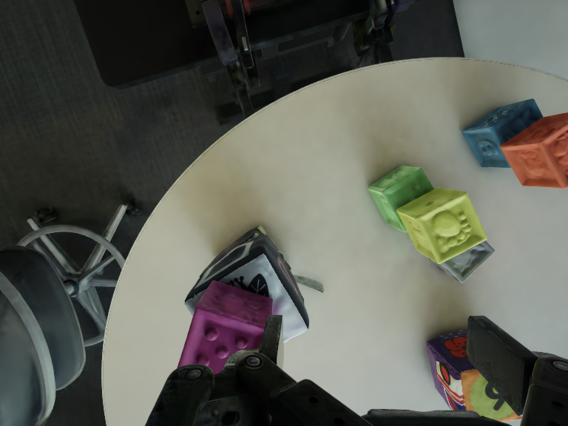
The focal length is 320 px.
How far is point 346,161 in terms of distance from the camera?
408mm

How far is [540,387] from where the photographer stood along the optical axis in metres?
0.086

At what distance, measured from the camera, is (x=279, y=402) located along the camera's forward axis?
0.085 m

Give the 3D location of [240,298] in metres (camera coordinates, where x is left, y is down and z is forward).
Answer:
(0.034, 0.068, 0.255)

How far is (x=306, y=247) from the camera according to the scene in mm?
424

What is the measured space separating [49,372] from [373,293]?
831mm

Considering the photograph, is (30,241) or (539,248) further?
(30,241)

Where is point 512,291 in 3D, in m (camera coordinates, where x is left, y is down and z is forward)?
(-0.311, 0.107, 0.437)

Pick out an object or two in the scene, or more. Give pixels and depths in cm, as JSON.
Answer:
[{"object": "blue block", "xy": [484, 148], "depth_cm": 38.8}, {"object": "green block", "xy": [393, 194], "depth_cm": 36.2}, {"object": "picture block", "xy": [243, 271], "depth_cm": 26.4}, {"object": "chair", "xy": [49, 321], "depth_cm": 94.1}, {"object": "yellow block", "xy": [428, 223], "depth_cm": 31.3}]

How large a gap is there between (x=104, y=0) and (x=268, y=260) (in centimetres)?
43.9

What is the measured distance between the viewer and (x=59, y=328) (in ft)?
3.100

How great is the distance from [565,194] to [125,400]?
66.0 cm

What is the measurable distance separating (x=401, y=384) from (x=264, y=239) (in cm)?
32.3

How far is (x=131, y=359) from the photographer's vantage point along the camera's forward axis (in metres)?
0.444

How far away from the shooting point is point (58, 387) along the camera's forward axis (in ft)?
3.191

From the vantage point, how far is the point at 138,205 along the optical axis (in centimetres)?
145.4

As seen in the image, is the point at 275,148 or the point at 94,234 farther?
the point at 94,234

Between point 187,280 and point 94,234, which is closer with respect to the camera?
point 187,280
